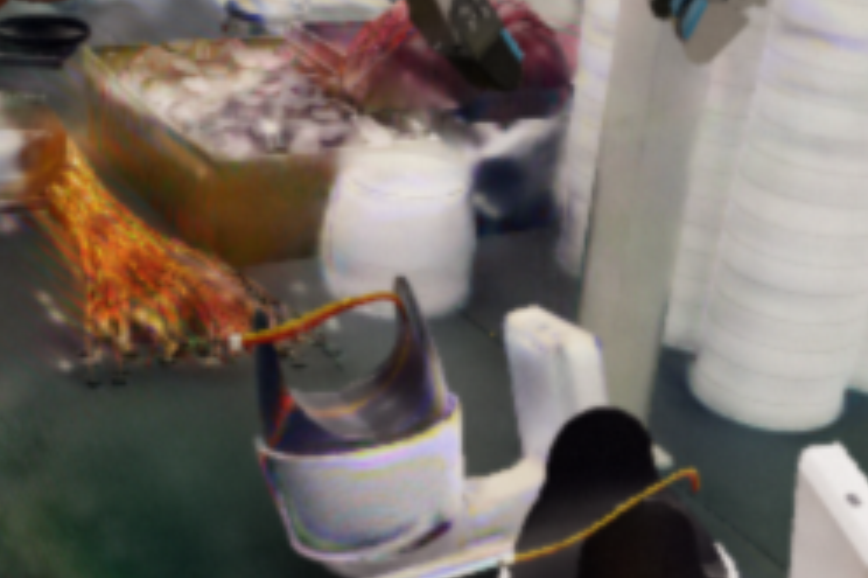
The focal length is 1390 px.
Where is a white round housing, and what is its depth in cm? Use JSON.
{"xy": [397, 415], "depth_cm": 72.9}
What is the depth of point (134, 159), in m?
1.25
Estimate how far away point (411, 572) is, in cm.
73.7
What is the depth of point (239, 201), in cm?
111.8
